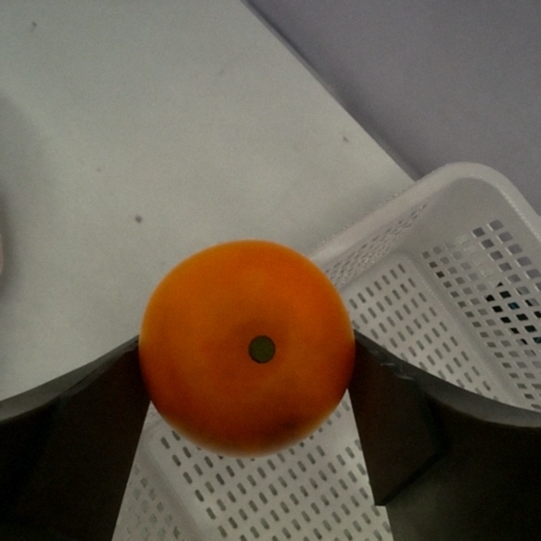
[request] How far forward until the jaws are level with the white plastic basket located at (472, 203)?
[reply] 12.1 centimeters
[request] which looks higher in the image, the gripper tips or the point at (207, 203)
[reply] the point at (207, 203)
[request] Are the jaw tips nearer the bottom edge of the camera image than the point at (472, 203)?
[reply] yes
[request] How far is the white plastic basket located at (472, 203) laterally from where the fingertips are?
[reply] right by 15.4 centimeters
